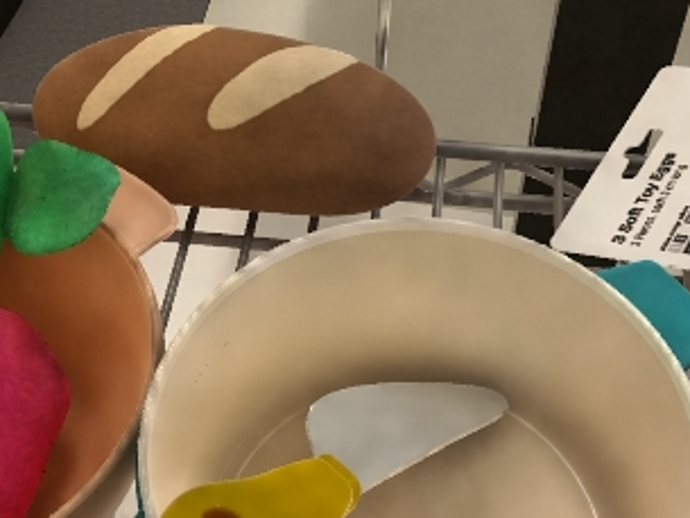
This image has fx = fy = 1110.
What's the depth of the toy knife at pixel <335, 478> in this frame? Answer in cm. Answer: 24.3 cm
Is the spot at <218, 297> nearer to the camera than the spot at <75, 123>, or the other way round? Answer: The spot at <218, 297>
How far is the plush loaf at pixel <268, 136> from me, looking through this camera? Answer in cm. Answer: 33.3 cm
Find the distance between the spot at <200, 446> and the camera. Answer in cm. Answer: 29.0 cm
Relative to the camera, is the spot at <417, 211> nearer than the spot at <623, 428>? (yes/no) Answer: No
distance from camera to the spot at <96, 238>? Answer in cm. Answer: 30.0 cm
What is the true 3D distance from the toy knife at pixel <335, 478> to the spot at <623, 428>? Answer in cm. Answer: 8.4 cm
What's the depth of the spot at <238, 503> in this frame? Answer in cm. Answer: 22.1 cm
